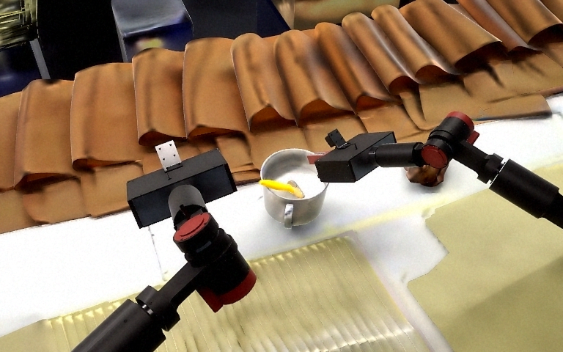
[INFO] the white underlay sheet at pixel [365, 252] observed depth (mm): 1206
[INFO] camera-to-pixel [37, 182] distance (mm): 1302
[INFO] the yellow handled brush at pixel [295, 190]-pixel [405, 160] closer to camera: pixel [405, 160]
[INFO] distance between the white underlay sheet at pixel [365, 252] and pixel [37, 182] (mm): 725
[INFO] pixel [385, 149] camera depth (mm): 1052
